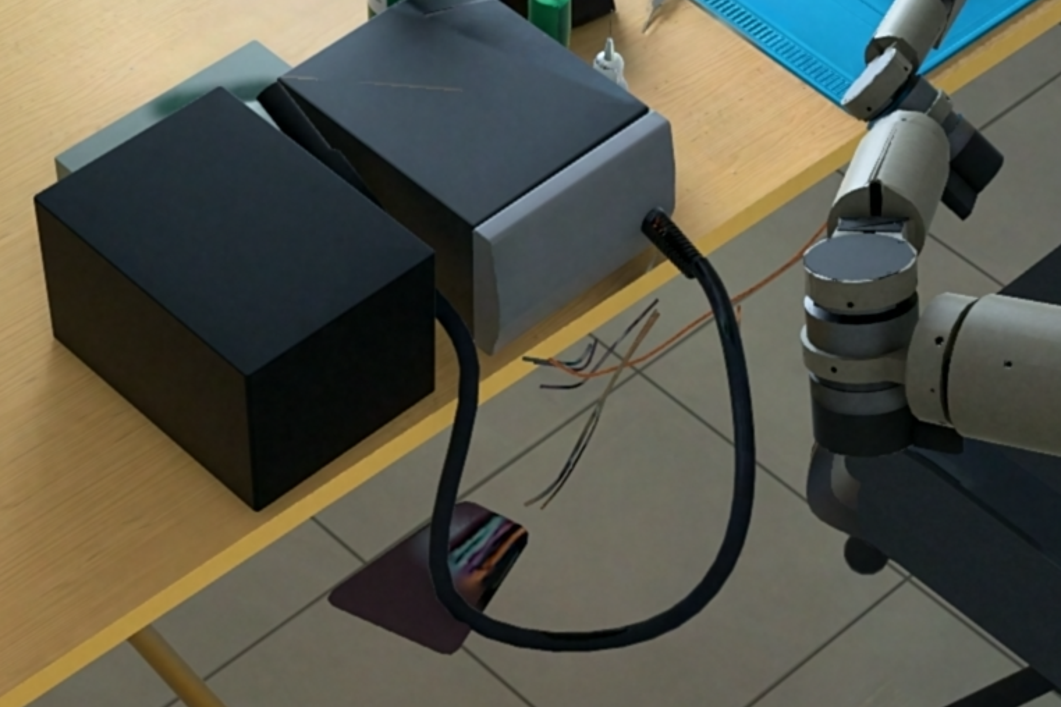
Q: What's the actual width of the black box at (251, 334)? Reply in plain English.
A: Edge to edge, the black box at (251, 334) spans 0.29m.
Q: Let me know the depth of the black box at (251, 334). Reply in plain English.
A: The black box at (251, 334) is at a depth of 2.05m.
